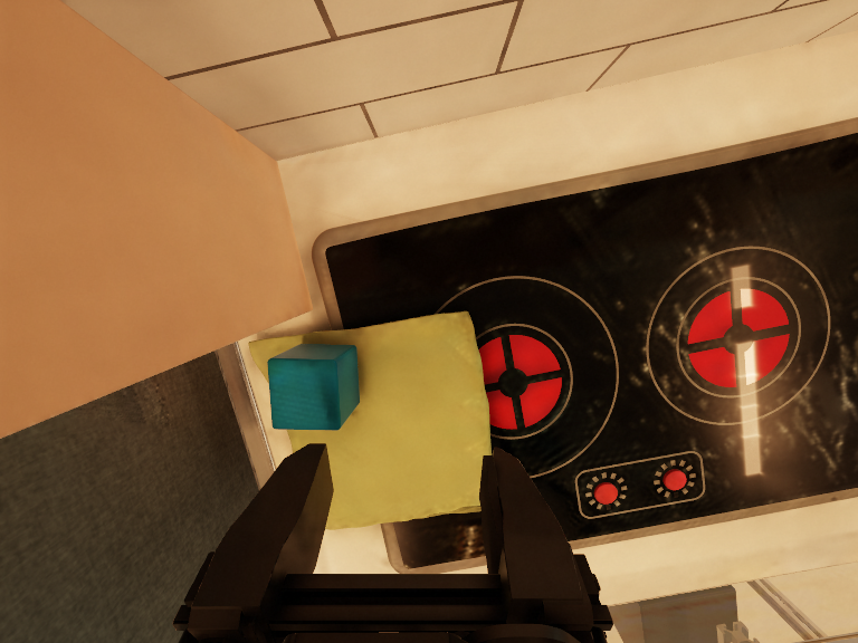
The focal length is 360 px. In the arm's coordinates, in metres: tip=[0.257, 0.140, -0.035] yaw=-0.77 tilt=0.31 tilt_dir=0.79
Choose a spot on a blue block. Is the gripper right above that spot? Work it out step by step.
Blue block: pixel (325, 378)
Going straight down, the gripper lands at: (411, 405)
Offset right in the image ≈ -0.032 m
Offset up in the image ≈ 0.025 m
Image right, in the arm's axes = (cos(yaw), sin(yaw)) = (cos(-0.77), sin(-0.77)) = (0.718, -0.696)
Image up, in the arm's axes = (-sin(yaw), cos(yaw)) = (0.696, 0.718)
Move = offset right × image right + offset up × image up = -0.032 × (0.718, -0.696) + 0.025 × (0.696, 0.718) = (-0.006, 0.040) m
Target = tip + move = (0.257, 0.140) + (-0.006, 0.040) = (0.251, 0.180) m
Distance to move = √((-0.006)² + 0.040²) = 0.040 m
Lined up (within 0.02 m)? 0.040 ≥ 0.02, so no
